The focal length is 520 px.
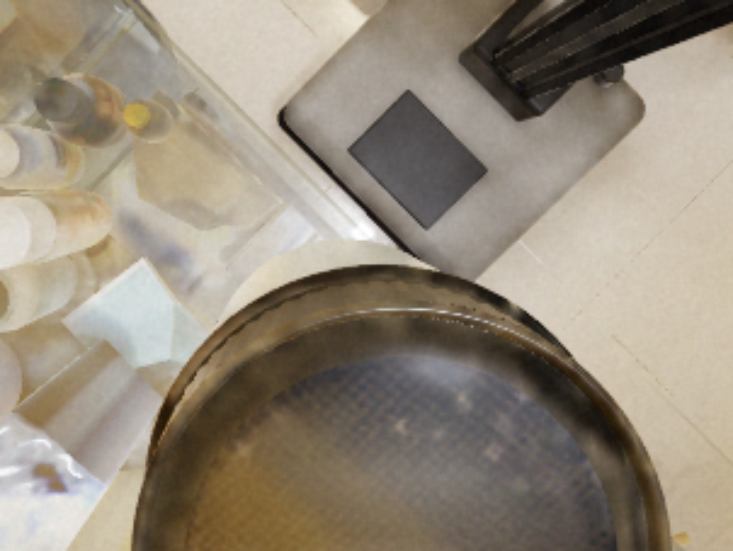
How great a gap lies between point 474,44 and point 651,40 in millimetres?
321

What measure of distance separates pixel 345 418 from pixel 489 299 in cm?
2.8

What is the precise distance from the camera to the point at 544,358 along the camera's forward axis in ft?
0.223

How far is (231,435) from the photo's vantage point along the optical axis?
63 millimetres

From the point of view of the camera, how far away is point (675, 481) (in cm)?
131.7

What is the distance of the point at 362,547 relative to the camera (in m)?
0.067

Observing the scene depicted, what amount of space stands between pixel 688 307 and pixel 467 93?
71.7cm

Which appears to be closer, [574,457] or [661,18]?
[574,457]

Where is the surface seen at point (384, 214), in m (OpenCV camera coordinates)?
(0.023, -0.114, 0.935)

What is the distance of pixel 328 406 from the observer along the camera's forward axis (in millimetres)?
64

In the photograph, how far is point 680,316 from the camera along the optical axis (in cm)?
125.5

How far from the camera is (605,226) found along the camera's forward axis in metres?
1.197

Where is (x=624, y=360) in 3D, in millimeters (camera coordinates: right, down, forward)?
(537, 171, 1254)

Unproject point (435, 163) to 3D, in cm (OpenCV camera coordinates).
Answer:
(11.0, -19.9, 91.0)

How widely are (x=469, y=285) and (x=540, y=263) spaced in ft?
3.816

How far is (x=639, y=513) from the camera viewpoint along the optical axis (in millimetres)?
73

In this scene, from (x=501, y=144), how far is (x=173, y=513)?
93.7 cm

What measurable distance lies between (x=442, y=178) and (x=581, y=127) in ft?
0.831

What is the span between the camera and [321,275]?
0.245 feet
